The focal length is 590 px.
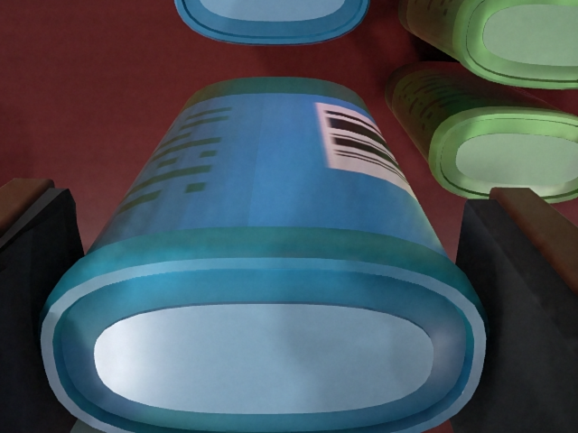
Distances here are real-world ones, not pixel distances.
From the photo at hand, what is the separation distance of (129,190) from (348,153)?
2.8 centimetres

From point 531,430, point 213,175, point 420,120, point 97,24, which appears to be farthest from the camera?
point 97,24

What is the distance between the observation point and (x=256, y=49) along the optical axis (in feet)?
0.65

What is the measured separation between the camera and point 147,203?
0.201 feet

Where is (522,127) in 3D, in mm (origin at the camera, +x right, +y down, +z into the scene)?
(52, -20, 130)

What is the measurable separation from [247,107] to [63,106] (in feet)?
0.44

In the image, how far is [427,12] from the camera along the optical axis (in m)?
0.15

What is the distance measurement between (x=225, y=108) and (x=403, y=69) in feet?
0.38

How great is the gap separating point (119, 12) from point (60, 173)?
63 millimetres

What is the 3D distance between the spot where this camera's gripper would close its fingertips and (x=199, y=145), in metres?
0.02

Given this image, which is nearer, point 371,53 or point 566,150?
point 566,150

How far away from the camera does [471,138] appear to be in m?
0.13

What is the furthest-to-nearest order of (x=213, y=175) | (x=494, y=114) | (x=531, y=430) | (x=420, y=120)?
(x=420, y=120) → (x=494, y=114) → (x=213, y=175) → (x=531, y=430)

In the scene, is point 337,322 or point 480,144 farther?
point 480,144

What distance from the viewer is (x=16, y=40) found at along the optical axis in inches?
7.74

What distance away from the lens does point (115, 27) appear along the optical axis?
0.640 feet

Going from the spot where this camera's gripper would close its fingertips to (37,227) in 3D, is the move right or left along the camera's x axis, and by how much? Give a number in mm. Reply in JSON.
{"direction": "left", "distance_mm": 21}

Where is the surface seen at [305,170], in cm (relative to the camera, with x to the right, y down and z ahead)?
(0.2, -0.5, 6.7)

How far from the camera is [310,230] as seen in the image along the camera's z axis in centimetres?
5.1

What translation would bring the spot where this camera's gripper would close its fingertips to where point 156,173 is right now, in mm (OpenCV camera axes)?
(-14, -14, 3)

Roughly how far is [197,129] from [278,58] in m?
0.12

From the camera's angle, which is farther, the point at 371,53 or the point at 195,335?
the point at 371,53

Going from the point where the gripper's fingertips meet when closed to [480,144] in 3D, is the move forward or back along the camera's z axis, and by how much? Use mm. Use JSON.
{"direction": "forward", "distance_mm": 63}

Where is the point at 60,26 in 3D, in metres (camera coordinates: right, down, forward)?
(-0.076, -0.063, 0.195)

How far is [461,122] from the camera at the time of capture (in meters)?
0.13

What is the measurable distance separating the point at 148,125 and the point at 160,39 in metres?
0.03

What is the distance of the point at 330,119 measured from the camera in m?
0.09
